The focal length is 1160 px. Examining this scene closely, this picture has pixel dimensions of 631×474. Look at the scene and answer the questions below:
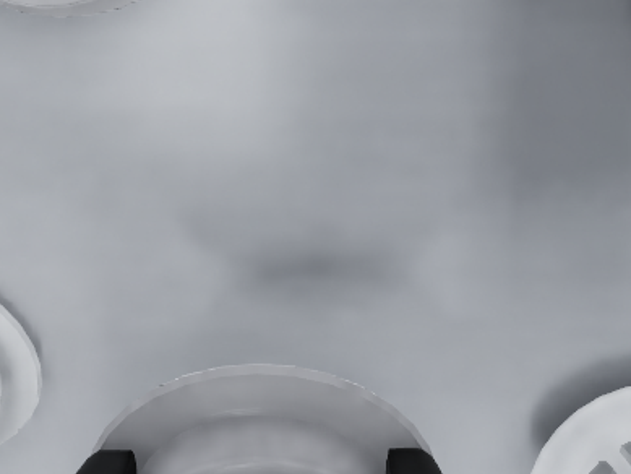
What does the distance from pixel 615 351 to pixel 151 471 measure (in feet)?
0.19

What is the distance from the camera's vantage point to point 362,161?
0.357ft

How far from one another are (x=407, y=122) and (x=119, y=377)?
0.04m

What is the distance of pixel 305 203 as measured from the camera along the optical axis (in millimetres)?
112

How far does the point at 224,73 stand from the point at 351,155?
14mm

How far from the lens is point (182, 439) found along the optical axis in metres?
0.09

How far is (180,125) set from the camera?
10.6cm

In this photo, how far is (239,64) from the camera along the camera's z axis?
10.3 centimetres

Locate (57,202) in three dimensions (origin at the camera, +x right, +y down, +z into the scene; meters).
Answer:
(-0.025, -0.003, 0.112)

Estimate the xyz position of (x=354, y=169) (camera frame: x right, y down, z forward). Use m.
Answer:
(0.004, -0.006, 0.109)

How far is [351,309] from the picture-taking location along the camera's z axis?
120 mm

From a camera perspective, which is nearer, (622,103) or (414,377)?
(622,103)

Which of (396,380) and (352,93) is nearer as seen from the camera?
(352,93)

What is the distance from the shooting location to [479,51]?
0.10m

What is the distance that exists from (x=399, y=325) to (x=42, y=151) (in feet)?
0.13

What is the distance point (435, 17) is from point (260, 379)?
3.6cm

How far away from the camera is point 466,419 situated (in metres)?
0.13

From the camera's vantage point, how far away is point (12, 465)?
0.13 m

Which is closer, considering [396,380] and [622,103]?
[622,103]

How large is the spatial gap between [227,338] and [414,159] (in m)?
0.03

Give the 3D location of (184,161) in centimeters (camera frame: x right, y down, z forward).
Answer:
(-1.2, -0.7, 10.9)
